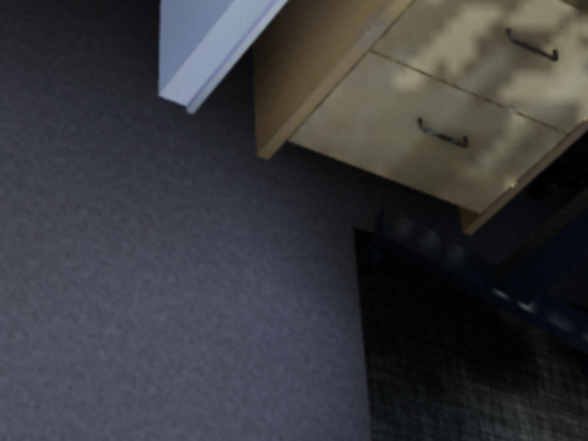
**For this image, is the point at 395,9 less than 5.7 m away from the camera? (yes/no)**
Yes

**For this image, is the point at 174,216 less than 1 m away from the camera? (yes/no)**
No

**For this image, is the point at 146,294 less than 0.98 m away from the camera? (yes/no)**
No

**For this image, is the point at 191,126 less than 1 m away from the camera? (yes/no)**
No

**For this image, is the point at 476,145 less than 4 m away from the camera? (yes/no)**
Yes

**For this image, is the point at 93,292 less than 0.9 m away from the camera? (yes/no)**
No

